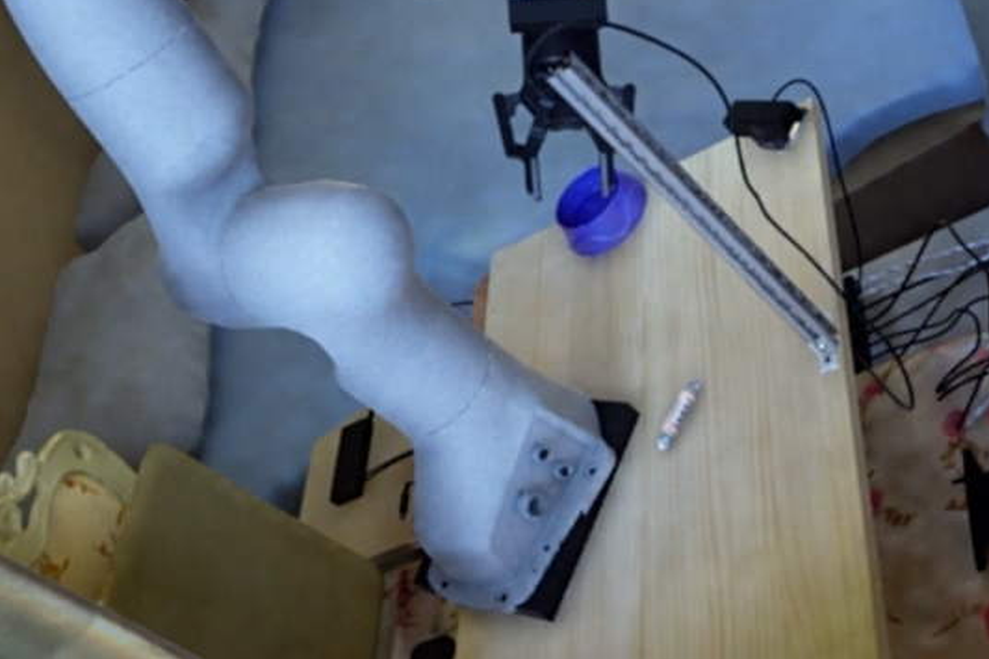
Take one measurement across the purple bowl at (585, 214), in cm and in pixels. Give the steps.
Actual size ≈ 9.9 cm
Edges: (566, 242), (633, 174)
Size in the image = √((633 − 566)² + (242 − 174)²) = 95 px
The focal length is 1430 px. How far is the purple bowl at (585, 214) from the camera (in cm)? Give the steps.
Distance from the camera = focal length × actual size ÷ size in the image = 1430 × 9.9 ÷ 95 = 149.0 cm
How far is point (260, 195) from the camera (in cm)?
109.1
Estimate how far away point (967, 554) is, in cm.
128.9
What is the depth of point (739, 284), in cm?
131.4
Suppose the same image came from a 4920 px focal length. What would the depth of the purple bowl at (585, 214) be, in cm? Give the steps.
Distance from the camera = focal length × actual size ÷ size in the image = 4920 × 9.9 ÷ 95 = 512.7 cm
